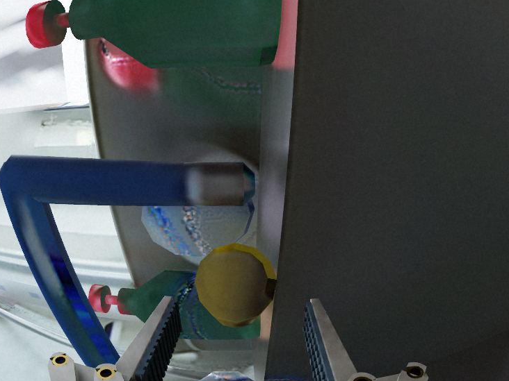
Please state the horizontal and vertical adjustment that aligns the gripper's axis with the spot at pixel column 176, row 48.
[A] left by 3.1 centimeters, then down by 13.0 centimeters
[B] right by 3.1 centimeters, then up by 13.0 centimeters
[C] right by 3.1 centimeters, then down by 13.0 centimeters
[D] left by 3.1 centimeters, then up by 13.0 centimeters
[D] left by 3.1 centimeters, then up by 13.0 centimeters
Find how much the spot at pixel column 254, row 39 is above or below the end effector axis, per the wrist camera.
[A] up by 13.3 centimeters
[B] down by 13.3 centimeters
[A] up by 13.3 centimeters
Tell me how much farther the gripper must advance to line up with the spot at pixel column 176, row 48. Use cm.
0.7 centimeters
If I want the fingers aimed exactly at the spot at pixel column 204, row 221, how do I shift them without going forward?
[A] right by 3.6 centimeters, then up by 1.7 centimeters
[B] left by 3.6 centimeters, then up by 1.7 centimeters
[B] left by 3.6 centimeters, then up by 1.7 centimeters
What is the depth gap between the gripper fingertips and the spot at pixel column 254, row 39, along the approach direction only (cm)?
0.6 centimeters
